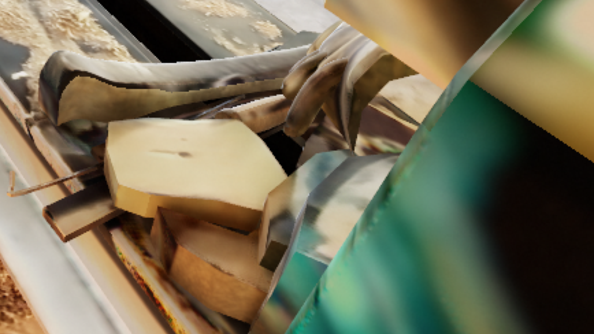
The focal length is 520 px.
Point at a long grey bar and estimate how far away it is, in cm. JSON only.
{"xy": [115, 85], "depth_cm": 39.3}
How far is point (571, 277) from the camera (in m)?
0.146
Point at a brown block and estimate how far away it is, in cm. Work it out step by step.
Location: (223, 289)
Endpoints: (199, 301), (219, 226)
Apparent span = sqrt((219 - 199)^2 + (301 - 226)^2) = 78 px
True span ≈ 4.6 cm
Distance from the camera = focal length * true span / apparent span = 520 * 4.6 / 78 = 30.7 cm
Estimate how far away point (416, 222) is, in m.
0.178
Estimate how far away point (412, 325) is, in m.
0.191
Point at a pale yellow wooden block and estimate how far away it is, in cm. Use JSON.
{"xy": [231, 181], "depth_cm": 34.5}
